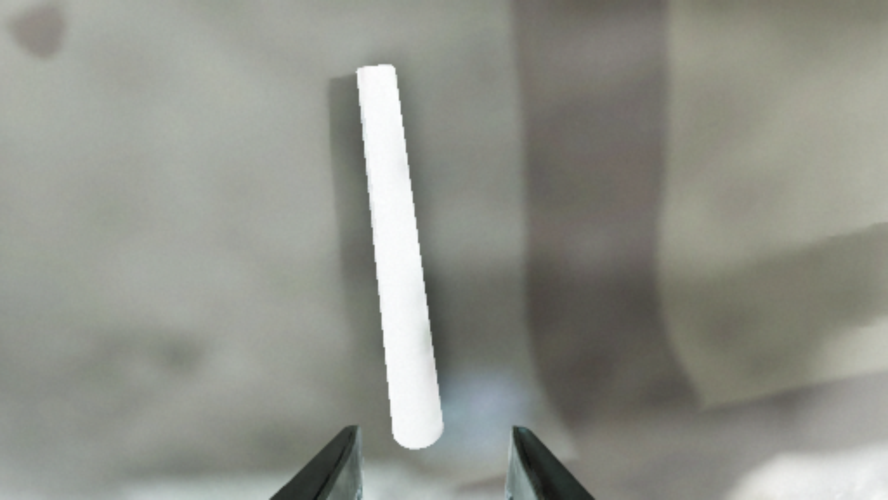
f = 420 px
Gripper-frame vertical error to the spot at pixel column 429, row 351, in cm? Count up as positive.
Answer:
-2.6
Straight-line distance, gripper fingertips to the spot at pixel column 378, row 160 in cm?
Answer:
9.8
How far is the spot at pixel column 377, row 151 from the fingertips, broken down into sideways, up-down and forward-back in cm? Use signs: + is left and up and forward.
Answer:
[2.0, 5.8, 7.9]
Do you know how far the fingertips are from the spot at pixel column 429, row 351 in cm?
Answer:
8.6
